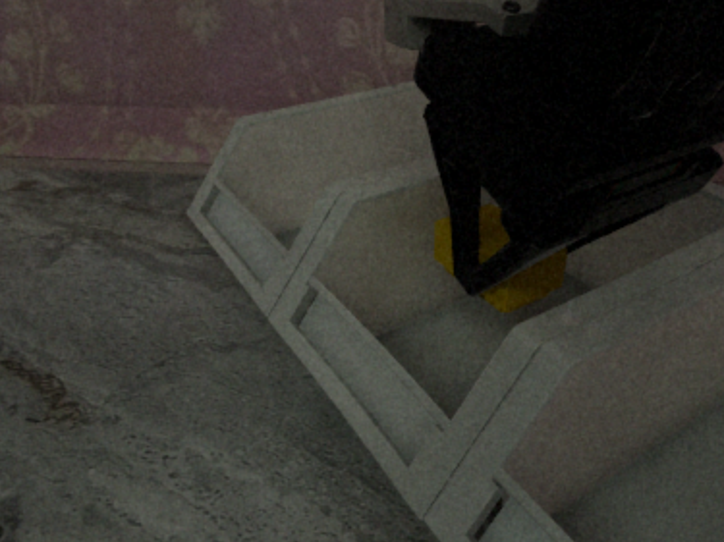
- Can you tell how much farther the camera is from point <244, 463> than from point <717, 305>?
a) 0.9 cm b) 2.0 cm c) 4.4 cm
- c
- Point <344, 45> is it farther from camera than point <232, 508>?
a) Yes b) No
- a
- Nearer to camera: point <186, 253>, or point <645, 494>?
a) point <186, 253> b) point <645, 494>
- b
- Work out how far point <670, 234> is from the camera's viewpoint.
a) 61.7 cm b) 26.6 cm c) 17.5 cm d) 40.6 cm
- b
